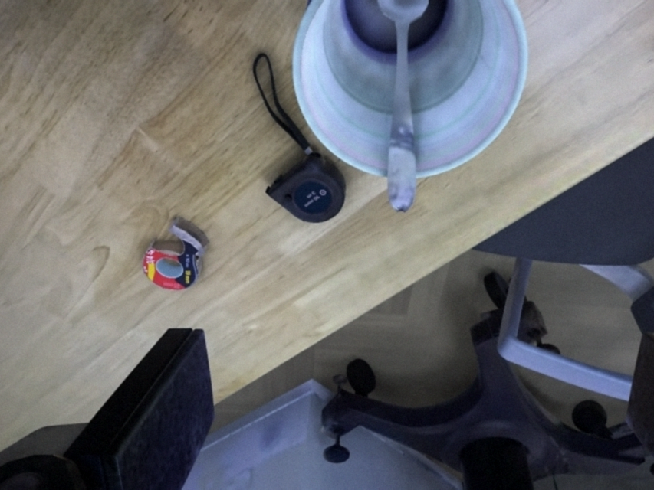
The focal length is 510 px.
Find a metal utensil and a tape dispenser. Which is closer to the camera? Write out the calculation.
Metal utensil: at (399, 158), depth ≈ 22.4 cm
Tape dispenser: at (190, 247), depth ≈ 53.5 cm
Comparison: 22.4 < 53.5
Answer: metal utensil
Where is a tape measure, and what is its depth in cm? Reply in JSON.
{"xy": [309, 188], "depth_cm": 47.3}
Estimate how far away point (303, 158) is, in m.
0.490
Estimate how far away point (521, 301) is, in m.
0.847
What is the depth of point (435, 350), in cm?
170.2
